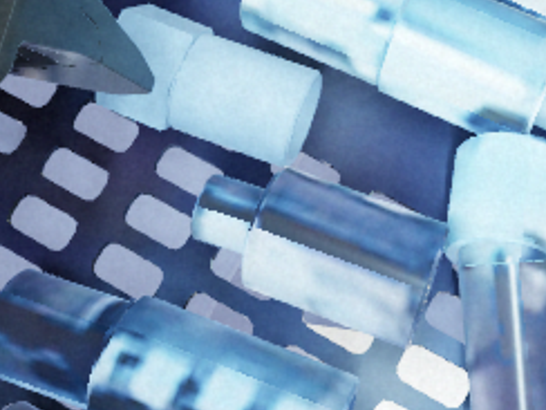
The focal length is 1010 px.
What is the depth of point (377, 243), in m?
0.245
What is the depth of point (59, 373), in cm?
24.3
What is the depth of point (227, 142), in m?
0.271
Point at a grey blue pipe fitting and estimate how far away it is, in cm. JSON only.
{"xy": [175, 48], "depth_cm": 26.9}
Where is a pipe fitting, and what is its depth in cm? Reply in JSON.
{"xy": [497, 90], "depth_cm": 25.7}
